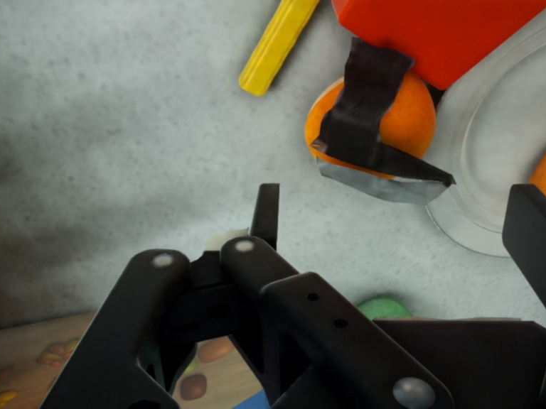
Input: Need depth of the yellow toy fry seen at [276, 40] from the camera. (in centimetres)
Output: 21.6 cm
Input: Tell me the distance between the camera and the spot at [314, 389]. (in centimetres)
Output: 8.6 cm
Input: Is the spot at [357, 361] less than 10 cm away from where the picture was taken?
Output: yep
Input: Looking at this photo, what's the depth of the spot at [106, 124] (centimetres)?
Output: 23.9 cm
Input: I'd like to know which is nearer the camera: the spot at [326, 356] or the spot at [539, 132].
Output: the spot at [326, 356]
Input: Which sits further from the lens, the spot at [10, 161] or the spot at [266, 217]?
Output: the spot at [10, 161]
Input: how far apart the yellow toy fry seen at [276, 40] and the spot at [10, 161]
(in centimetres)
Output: 13.5 cm
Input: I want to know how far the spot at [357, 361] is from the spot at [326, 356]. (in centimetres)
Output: 0.5 cm
